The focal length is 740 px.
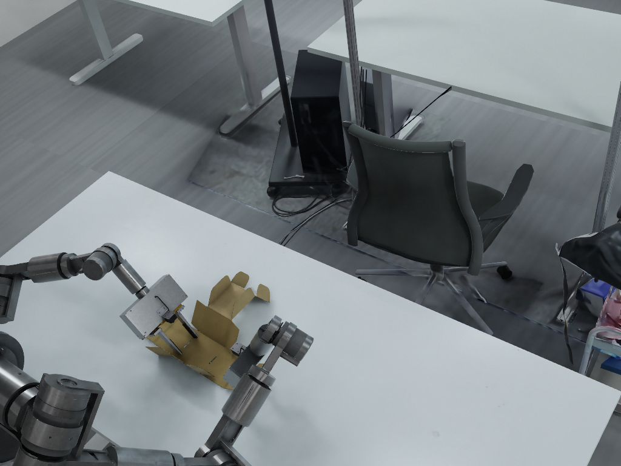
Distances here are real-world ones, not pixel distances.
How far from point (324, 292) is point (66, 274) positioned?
69.6cm

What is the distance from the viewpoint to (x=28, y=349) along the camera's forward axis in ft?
6.837

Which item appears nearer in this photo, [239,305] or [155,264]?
[239,305]

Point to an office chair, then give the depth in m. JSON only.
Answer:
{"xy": [403, 222], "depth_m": 2.467}

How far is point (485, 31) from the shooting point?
301.9 cm

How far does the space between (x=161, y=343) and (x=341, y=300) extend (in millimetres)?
511

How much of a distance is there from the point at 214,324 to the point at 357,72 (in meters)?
1.377

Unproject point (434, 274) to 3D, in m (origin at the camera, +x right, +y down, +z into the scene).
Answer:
(0.485, 0.163, 2.898)

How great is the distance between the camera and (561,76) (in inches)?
107.63

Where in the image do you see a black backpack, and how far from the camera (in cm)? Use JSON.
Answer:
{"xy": [587, 255], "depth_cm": 218.1}

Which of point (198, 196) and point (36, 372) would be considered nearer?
point (36, 372)

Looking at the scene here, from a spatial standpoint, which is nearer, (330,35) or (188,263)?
(188,263)

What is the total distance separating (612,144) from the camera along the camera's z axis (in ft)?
8.082

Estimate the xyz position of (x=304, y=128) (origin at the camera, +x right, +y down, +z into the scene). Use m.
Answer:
(-0.029, -0.475, 3.383)

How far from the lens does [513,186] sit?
8.188ft

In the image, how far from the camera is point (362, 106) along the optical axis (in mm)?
3089

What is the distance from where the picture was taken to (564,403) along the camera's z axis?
5.747ft

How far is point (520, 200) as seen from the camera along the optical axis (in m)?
2.442

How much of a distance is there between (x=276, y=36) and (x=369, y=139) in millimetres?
1351
